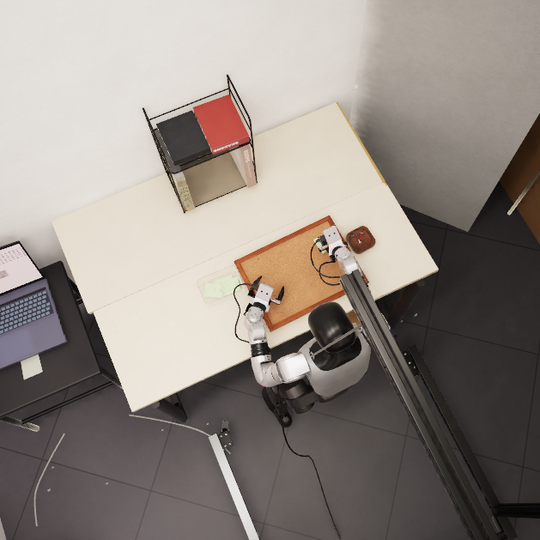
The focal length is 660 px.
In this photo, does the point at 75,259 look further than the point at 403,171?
No

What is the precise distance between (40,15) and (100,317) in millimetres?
1085

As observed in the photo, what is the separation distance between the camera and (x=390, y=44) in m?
2.333

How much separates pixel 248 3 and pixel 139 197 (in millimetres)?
887

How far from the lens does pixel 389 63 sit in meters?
2.429

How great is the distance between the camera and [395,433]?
295.9 centimetres

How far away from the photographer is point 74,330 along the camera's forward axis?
254.3 cm

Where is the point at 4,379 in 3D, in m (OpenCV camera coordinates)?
(-0.997, 0.413, 2.486)

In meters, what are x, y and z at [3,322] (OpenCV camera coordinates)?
(-1.026, 0.201, 2.543)

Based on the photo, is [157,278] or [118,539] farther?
[118,539]

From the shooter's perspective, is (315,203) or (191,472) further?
(191,472)

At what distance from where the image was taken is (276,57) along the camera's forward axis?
7.363 ft

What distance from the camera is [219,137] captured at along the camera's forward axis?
2.224m

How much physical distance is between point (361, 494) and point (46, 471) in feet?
4.598

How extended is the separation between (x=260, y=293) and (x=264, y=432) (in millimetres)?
998

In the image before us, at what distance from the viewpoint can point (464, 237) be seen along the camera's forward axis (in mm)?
3266

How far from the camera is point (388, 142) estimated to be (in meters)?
2.895
